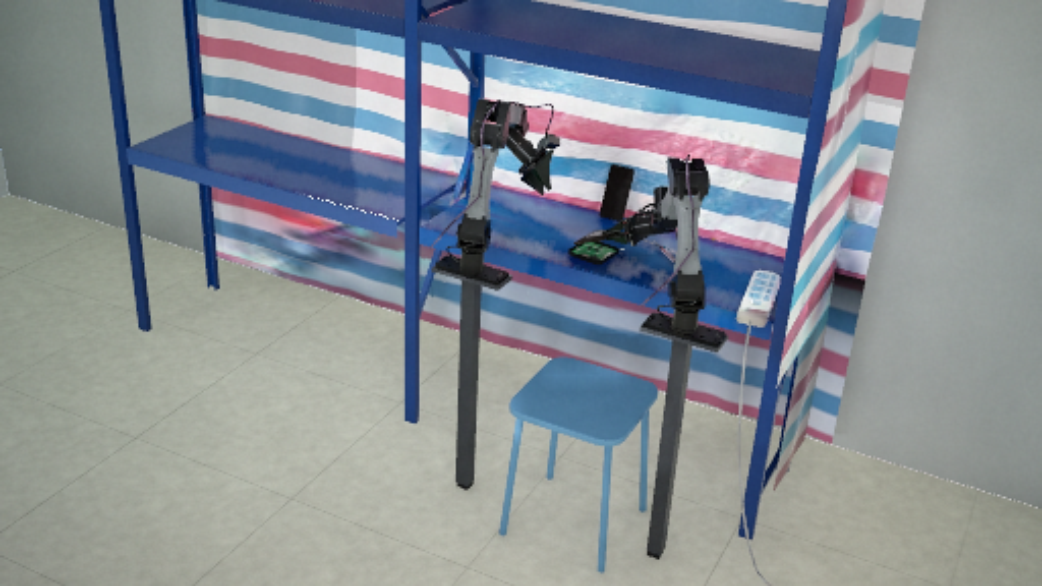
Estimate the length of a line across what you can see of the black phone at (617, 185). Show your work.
Real size ≈ 16.5 cm
Edge pixels: (610, 219), (622, 167)
Size in the image = √((622 − 610)² + (219 − 167)²) = 53 px
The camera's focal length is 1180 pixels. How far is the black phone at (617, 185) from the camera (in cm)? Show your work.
Distance = focal length × real size / size in the image = 1180 × 16.5 / 53 = 367.4 cm
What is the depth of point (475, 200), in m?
3.182
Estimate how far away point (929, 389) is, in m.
3.648
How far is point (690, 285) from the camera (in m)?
2.956
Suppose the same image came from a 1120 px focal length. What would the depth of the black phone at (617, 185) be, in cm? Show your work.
Distance = focal length × real size / size in the image = 1120 × 16.5 / 53 = 348.7 cm
